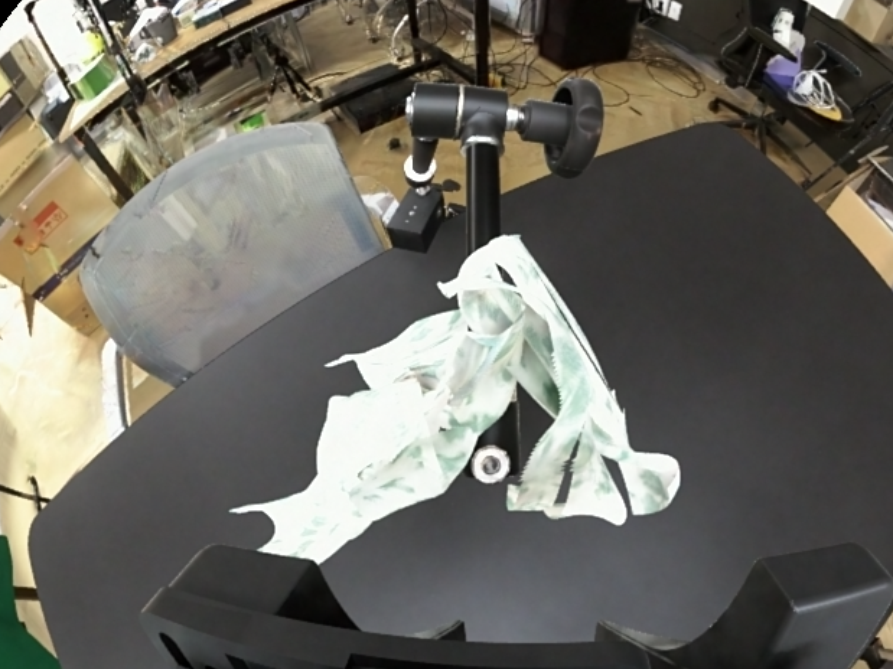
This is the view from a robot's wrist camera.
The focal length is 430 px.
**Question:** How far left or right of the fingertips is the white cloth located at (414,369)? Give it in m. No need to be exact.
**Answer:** Estimate: 0.06 m to the left.

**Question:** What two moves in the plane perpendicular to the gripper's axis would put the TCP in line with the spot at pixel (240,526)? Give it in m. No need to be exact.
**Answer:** It's 0.28 m to the left and 0.11 m down in the gripper's frame.

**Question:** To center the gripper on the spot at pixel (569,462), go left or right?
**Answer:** I'm going with right.

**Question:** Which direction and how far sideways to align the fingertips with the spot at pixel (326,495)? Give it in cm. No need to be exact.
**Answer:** Approximately 10 cm to the left.

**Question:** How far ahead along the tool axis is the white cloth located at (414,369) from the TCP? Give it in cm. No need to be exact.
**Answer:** Around 11 cm forward.

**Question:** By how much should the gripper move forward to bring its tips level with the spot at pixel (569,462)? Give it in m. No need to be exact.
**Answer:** Approximately 0.24 m.

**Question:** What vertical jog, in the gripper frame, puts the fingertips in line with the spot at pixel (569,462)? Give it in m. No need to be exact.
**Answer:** The gripper should go 0.06 m down.

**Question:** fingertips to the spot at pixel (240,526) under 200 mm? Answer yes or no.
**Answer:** no

